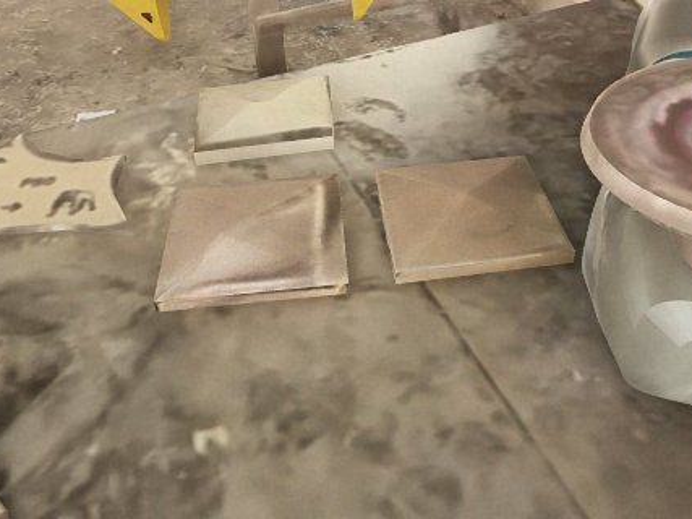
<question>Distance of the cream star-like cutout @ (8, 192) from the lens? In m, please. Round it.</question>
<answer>about 0.34 meters</answer>
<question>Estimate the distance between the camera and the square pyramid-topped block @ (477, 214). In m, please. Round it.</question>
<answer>about 0.28 meters</answer>
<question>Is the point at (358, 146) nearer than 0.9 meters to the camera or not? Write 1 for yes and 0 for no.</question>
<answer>1</answer>
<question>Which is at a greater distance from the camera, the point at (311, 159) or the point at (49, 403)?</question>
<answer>the point at (311, 159)</answer>
